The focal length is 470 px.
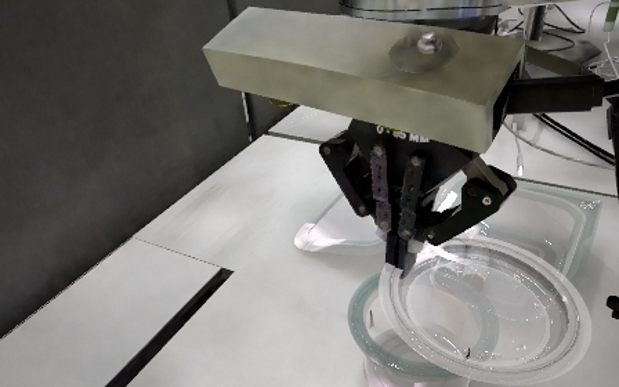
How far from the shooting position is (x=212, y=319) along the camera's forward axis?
19.70 inches

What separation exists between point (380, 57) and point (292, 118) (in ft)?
2.50

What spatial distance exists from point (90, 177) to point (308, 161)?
33.3 centimetres

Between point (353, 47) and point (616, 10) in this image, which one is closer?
point (353, 47)

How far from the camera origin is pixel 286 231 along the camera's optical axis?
2.046ft

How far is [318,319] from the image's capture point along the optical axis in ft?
1.60

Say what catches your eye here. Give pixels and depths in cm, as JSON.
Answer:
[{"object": "round lid", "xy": [458, 297], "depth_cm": 32.2}]

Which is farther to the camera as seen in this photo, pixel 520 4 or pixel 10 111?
pixel 10 111

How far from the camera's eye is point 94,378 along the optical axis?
1.468 ft

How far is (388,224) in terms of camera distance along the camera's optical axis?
31.5 centimetres

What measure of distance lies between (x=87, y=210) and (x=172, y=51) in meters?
0.25

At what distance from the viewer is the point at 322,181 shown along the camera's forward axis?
28.47 inches

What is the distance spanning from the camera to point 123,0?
0.60m

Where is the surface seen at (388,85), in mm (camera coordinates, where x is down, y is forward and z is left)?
(-38, 167, -28)

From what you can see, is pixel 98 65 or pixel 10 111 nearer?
pixel 10 111

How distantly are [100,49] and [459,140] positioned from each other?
53.9 cm

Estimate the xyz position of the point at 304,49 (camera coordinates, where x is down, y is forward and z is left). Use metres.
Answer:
(-0.058, 0.194, 0.002)

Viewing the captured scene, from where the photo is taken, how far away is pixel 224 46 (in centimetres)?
21.4
